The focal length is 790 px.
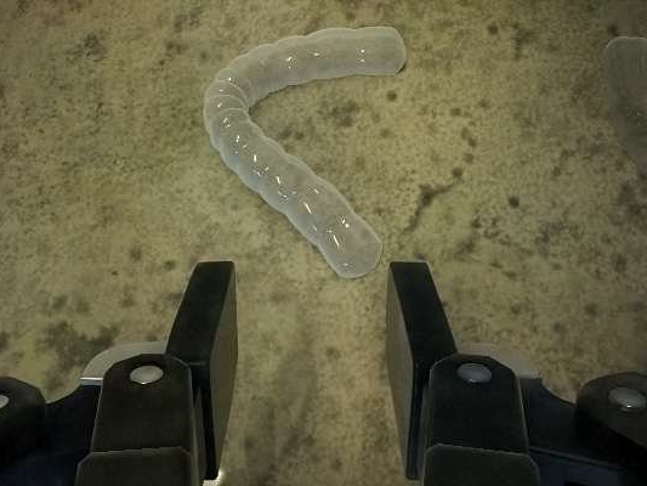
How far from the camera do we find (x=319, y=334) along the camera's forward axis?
20.3 centimetres

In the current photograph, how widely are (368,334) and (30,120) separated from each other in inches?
4.55

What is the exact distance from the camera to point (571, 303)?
206 mm

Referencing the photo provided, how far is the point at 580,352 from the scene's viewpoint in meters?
0.201

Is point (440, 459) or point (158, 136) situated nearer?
point (440, 459)

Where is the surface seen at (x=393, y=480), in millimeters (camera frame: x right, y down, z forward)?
(17, 57, 189)

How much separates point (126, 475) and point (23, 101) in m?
0.179

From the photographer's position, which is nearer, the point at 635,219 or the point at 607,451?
the point at 607,451

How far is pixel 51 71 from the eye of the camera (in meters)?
0.235

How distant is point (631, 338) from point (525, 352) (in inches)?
1.10

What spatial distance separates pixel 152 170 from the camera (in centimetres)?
22.2

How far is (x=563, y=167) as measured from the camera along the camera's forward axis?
0.728ft

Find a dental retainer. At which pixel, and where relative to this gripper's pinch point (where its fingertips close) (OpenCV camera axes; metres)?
(633, 105), offset (0.088, -0.051, 0.068)

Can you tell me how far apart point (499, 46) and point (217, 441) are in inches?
6.36

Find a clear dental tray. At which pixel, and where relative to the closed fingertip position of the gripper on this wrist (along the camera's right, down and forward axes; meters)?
[227, 135], offset (-0.023, -0.041, 0.058)

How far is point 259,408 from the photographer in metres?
0.196

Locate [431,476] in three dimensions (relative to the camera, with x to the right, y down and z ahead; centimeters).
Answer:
(1.1, 2.4, 8.0)

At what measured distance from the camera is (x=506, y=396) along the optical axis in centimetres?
10.0

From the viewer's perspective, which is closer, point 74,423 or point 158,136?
point 74,423
